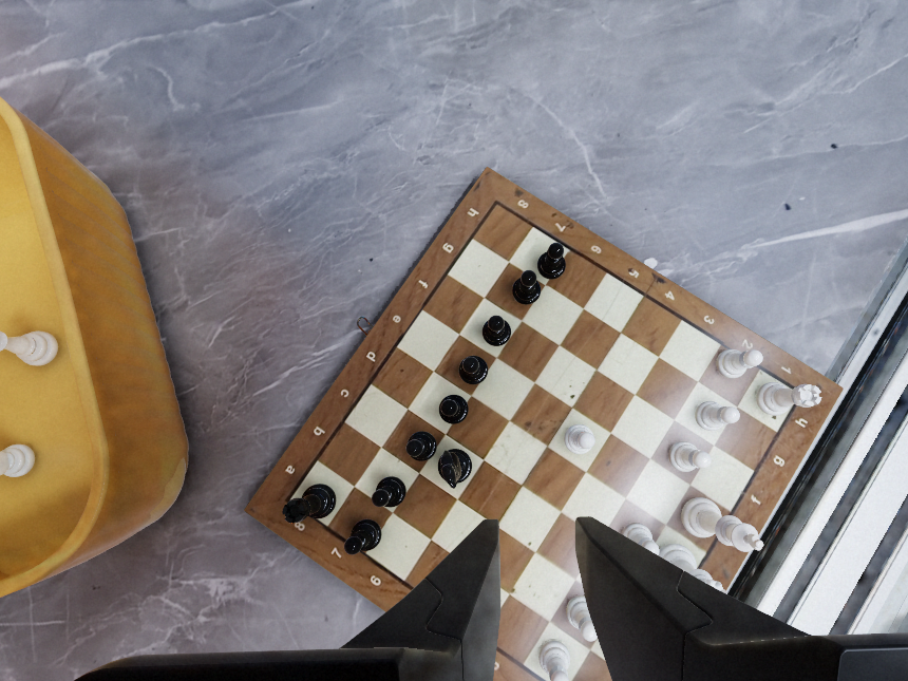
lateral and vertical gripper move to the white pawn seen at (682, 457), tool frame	right 8.7 centimetres and down 1.5 centimetres
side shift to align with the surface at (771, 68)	right 16.7 centimetres
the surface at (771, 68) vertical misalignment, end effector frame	up 21.8 centimetres
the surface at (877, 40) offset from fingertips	right 23.7 centimetres, up 23.6 centimetres and forward 19.4 centimetres
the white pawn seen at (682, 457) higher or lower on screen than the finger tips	higher
